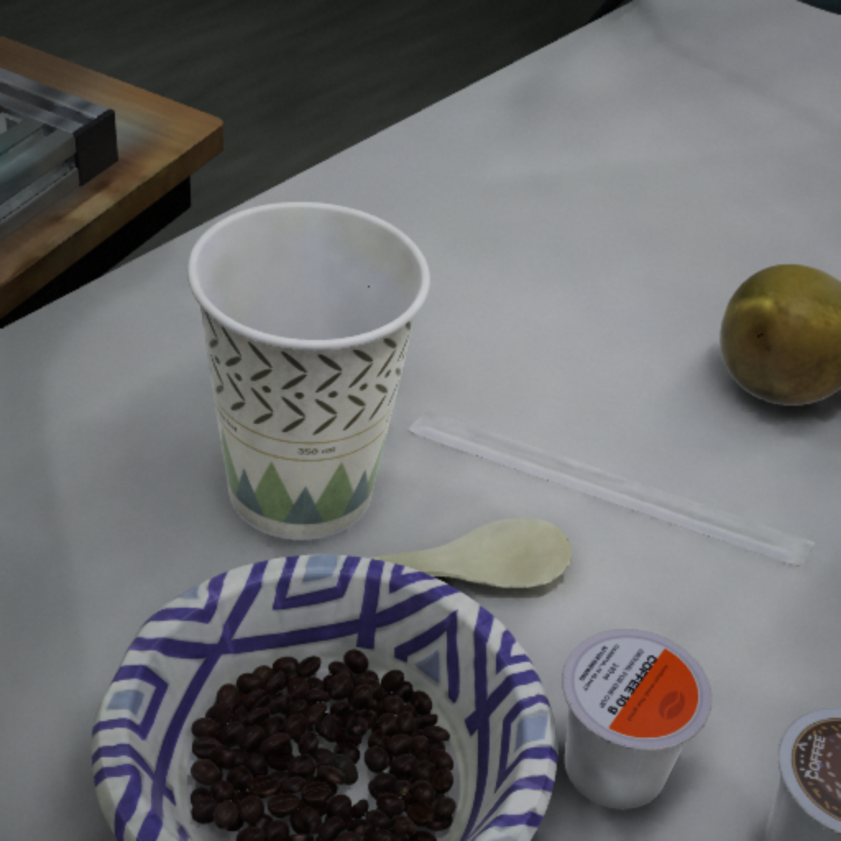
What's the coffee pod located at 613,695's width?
4.6 centimeters
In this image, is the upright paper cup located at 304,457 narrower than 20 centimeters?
yep
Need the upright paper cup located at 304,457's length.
13.0 centimeters
